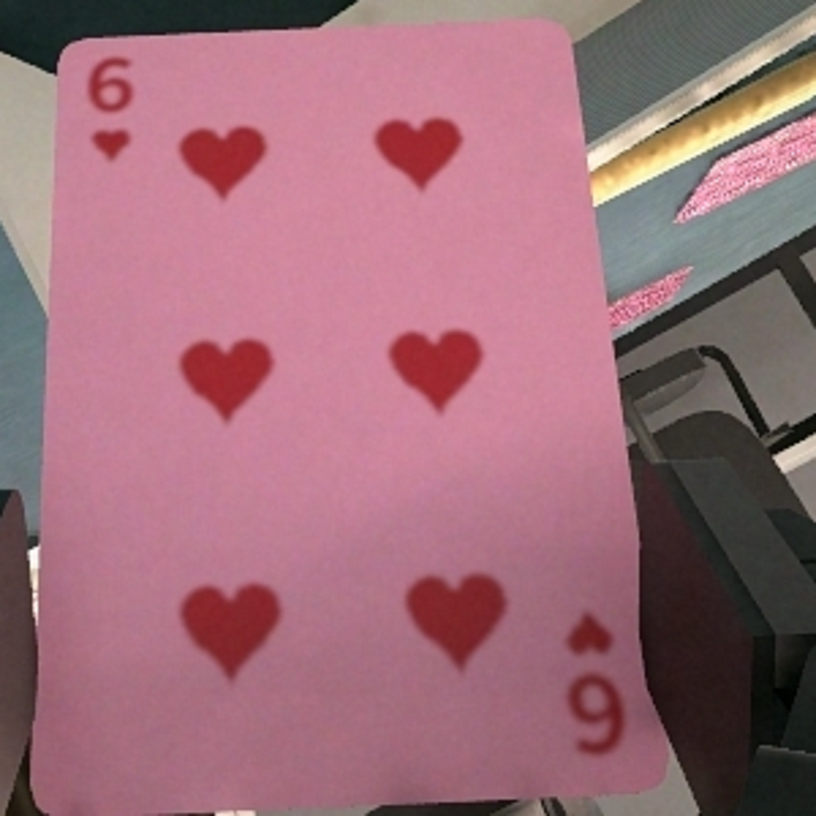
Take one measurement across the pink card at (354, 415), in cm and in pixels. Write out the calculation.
Actual size ≈ 5.7 cm
Edges: (44, 430), (619, 404)
Size in the image = √((619 − 44)² + (430 − 404)²) = 576 px
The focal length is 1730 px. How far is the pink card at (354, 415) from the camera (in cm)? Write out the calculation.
Distance from the camera = focal length × actual size ÷ size in the image = 1730 × 5.7 ÷ 576 = 17.1 cm
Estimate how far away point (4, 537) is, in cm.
14.5
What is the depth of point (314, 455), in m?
0.168
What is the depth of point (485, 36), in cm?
19.2
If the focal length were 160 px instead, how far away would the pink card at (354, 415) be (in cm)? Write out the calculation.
Distance from the camera = focal length × actual size ÷ size in the image = 160 × 5.7 ÷ 576 = 1.6 cm
